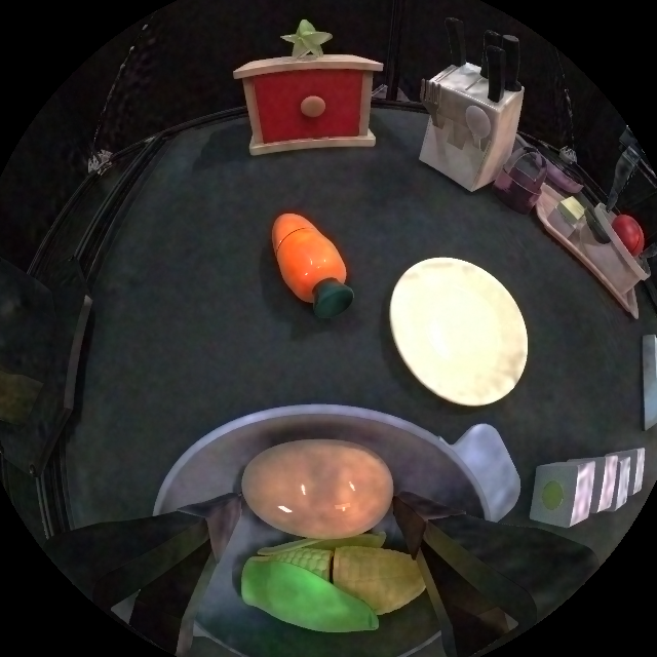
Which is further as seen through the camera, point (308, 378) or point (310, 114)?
point (310, 114)

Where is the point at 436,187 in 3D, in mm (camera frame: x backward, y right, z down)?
(-207, 109, -142)

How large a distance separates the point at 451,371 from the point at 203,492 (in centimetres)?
13.9

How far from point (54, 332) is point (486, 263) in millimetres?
351

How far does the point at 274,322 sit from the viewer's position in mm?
144

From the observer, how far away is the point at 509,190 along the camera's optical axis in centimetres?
18.8

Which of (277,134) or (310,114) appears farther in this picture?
(277,134)

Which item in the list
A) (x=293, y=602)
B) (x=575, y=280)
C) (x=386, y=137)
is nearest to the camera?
(x=293, y=602)

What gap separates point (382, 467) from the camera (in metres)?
0.08

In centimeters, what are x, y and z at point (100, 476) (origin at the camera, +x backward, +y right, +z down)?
(-9.6, -15.6, 10.1)

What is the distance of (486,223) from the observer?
0.19 metres

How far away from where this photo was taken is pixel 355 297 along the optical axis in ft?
0.50

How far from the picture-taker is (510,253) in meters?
0.17

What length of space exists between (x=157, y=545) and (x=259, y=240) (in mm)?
182

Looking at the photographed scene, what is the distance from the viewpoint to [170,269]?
0.534ft

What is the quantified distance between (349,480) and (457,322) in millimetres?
114

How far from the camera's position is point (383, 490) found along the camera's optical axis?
73 mm
